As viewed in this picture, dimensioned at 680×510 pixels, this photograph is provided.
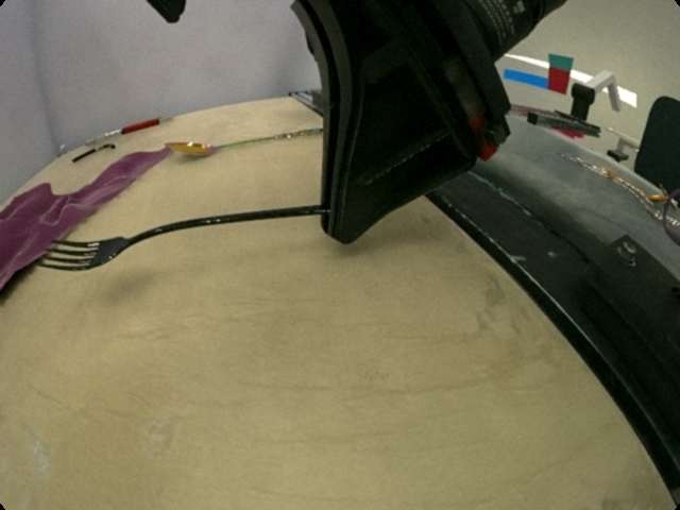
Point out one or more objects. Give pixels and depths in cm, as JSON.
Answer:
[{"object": "adjustable wrench", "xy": [129, 128], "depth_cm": 51.7}, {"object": "black fork", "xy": [109, 252], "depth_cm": 11.2}, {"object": "iridescent rainbow spoon", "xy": [191, 147], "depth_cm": 31.4}, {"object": "purple napkin", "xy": [34, 231], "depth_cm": 16.4}]

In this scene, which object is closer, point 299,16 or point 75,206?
point 299,16

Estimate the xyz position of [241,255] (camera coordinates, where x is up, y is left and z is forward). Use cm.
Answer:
(0.0, 5.6, 15.8)

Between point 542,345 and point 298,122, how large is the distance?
0.427 m

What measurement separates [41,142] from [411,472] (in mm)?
1002

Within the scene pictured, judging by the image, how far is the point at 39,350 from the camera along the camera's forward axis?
9.3cm

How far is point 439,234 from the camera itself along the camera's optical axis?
174 millimetres

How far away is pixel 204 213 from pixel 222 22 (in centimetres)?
69.5

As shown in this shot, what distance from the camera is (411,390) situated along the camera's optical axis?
96 mm

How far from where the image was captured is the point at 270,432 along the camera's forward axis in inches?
3.28

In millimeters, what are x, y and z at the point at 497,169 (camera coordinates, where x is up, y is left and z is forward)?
(89, -165, 264)

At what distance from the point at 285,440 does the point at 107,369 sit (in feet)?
0.289

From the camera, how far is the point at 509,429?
79mm

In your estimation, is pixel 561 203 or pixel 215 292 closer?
pixel 215 292

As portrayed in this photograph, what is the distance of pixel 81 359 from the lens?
9.5 centimetres

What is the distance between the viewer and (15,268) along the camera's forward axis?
0.127m

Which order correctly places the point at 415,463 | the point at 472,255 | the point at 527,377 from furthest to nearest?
the point at 472,255, the point at 527,377, the point at 415,463

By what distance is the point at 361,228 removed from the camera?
0.144 m
